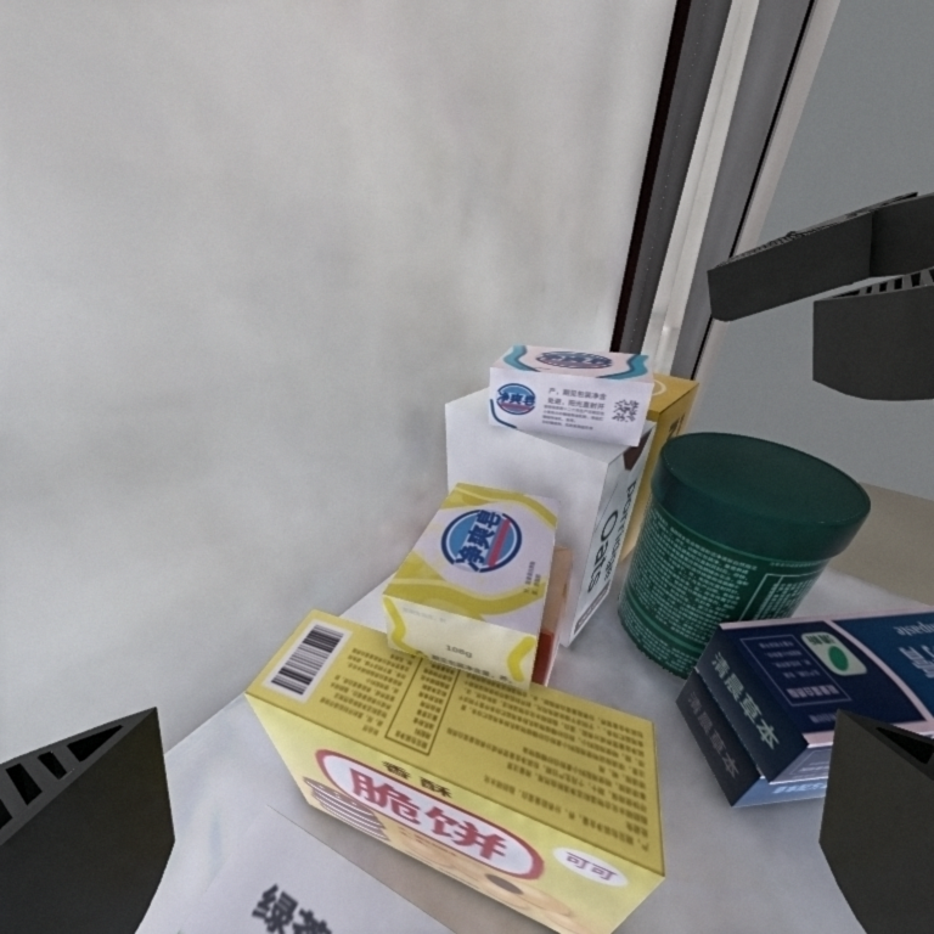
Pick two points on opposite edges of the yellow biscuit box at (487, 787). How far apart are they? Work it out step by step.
Actual size ≈ 15.1 cm
Edge pixels: (254, 710), (663, 846)
Size in the image = √((663 - 254)² + (846 - 710)²) = 431 px
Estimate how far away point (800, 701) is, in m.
0.17
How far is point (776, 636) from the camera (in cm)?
20.1
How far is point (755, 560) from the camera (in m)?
0.20
